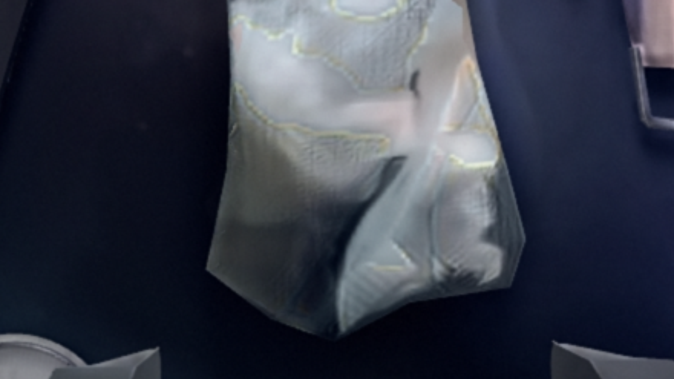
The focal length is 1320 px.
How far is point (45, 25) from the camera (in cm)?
29.2
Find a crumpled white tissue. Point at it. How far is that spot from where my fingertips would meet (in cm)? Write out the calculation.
Where the fingertips would meet: at (350, 359), depth ≈ 23.4 cm
Crumpled white tissue: at (314, 155), depth ≈ 28.2 cm
Ahead = object depth - fingertip depth = 28.2 - 23.4 = 4.8 cm
Right of the fingertips ≈ -0.4 cm
Down from the fingertips ≈ -4.2 cm
Straight-line distance = sqrt(ahead^2 + right^2 + down^2) = sqrt(4.8^2 + (-0.4)^2 + (-4.2)^2) = 6.4 cm
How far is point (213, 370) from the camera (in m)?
0.312
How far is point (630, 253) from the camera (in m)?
0.301
